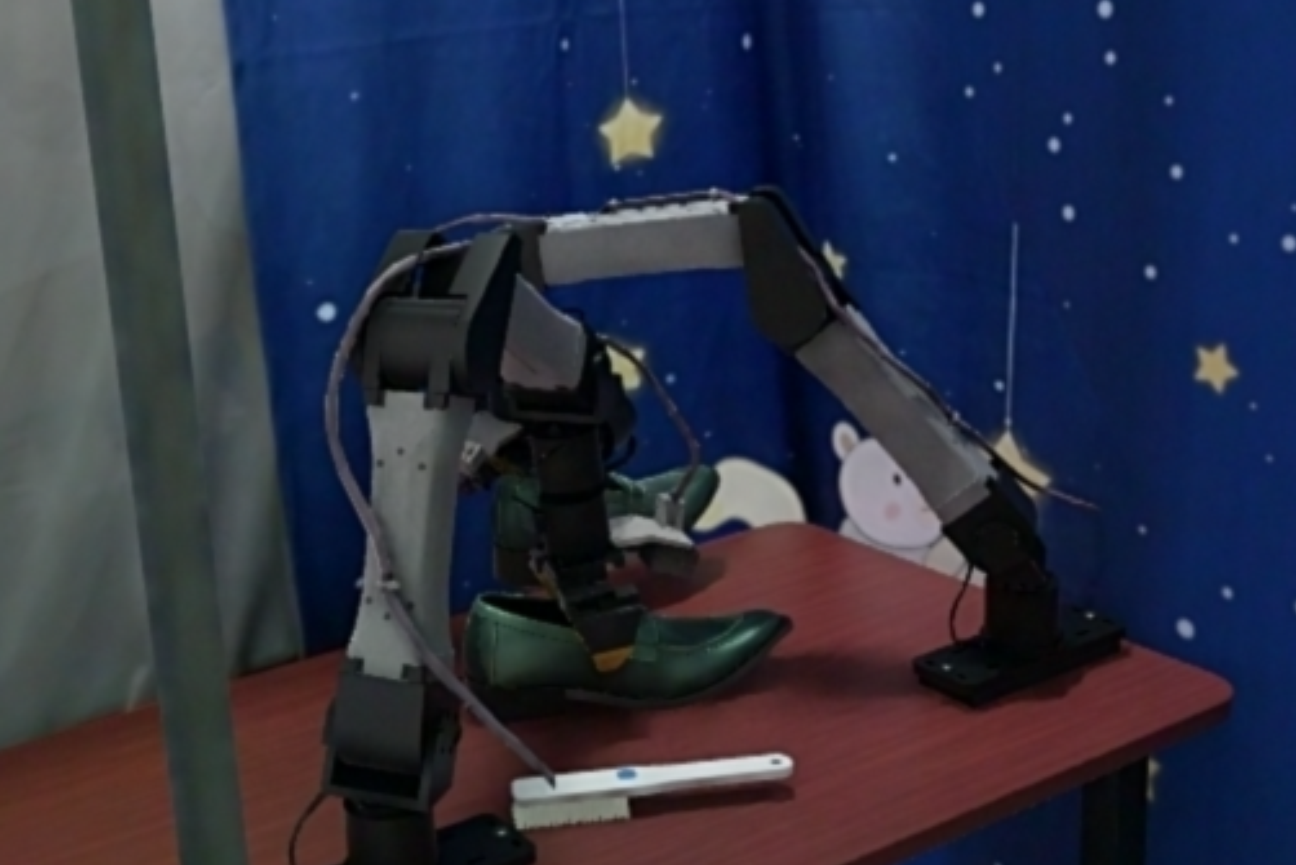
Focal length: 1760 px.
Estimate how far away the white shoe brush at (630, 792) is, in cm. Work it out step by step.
Physical size ≈ 20.9 cm
Edge pixels: (513, 805), (787, 775)
Size in the image = √((787 - 513)² + (805 - 775)²) = 276 px
Distance from the camera = focal length × physical size / size in the image = 1760 × 20.9 / 276 = 133.3 cm
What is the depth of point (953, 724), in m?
1.435
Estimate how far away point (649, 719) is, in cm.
148.2
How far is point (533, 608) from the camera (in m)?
1.544
